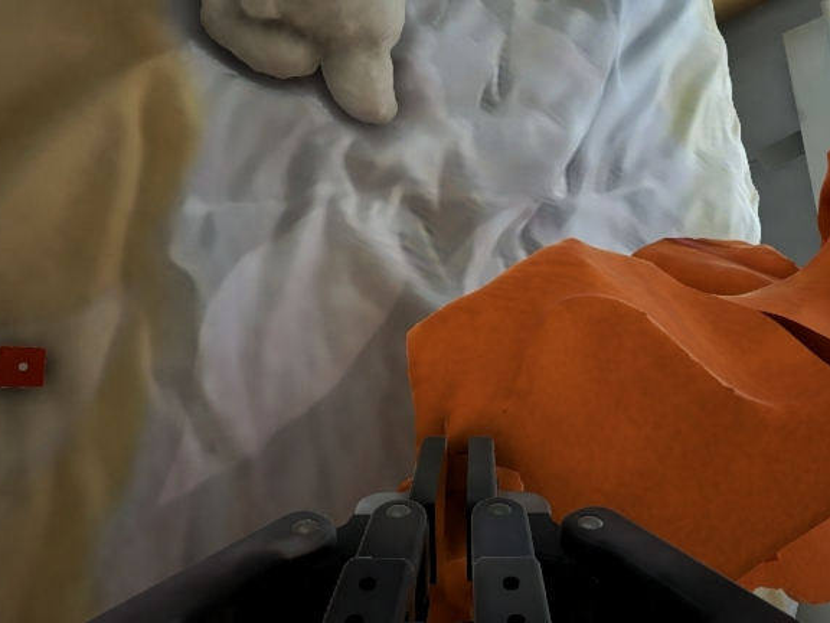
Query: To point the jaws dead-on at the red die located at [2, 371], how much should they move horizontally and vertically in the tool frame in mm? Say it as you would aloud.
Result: one hundred seventy-one millimetres left, nine millimetres up
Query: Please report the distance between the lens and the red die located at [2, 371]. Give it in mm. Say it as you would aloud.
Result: two hundred thirty-nine millimetres
